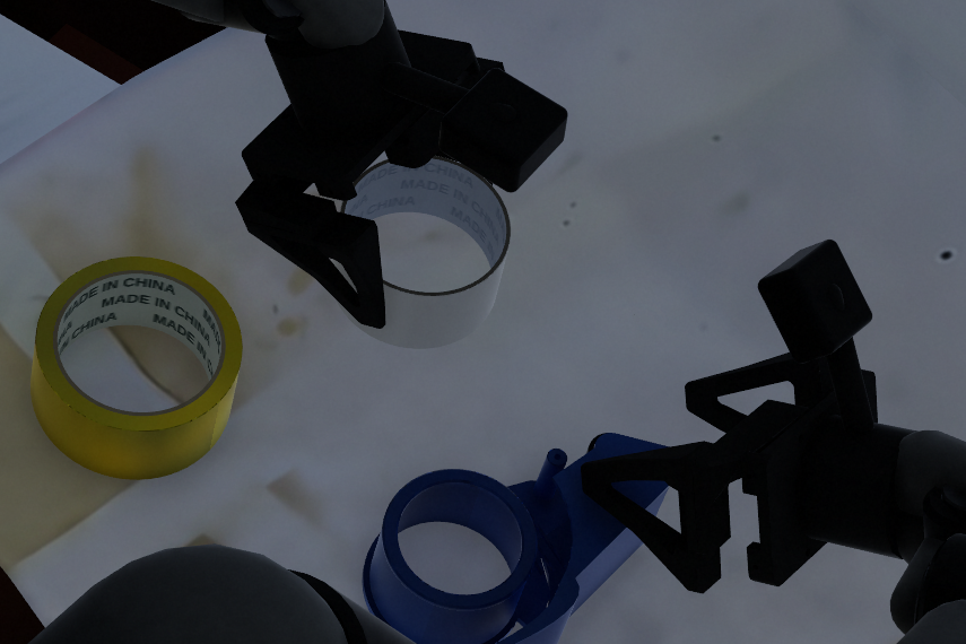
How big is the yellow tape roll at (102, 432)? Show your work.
Physical span ≈ 10.5 cm
Edge pixels: (112, 476), (156, 258)
Span in the image = sqrt((156 - 112)^2 + (476 - 258)^2) = 222 px
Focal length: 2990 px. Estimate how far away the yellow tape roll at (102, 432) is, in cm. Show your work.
Distance from the camera = focal length * physical span / span in the image = 2990 * 10.5 / 222 = 141.4 cm
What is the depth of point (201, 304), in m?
1.42
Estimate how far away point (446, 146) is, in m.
1.30
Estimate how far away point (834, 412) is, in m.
1.35
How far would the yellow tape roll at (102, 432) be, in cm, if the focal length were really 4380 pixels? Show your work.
Distance from the camera = focal length * physical span / span in the image = 4380 * 10.5 / 222 = 207.2 cm
